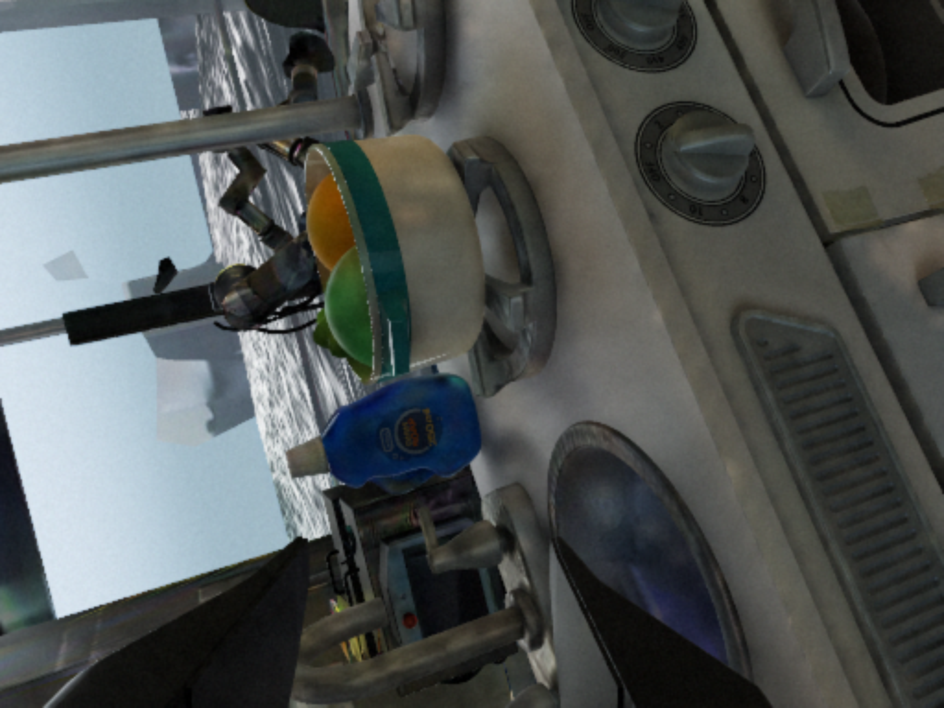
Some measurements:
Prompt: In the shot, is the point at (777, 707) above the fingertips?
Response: No

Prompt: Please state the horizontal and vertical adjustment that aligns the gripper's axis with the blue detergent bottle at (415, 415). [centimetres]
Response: Left by 2.6cm, then down by 2.1cm

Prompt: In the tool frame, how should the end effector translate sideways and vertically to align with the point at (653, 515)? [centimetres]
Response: Right by 11.0cm, then down by 6.1cm

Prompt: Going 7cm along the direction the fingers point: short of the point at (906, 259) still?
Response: Yes

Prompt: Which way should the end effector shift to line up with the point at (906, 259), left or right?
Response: Right

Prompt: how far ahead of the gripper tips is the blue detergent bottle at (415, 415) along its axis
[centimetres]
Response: About 31.2cm

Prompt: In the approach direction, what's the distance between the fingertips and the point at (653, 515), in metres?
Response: About 0.232m

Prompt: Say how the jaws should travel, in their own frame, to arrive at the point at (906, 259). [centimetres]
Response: Right by 19.3cm, then up by 7.6cm, then forward by 14.6cm

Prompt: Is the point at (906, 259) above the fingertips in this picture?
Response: Yes

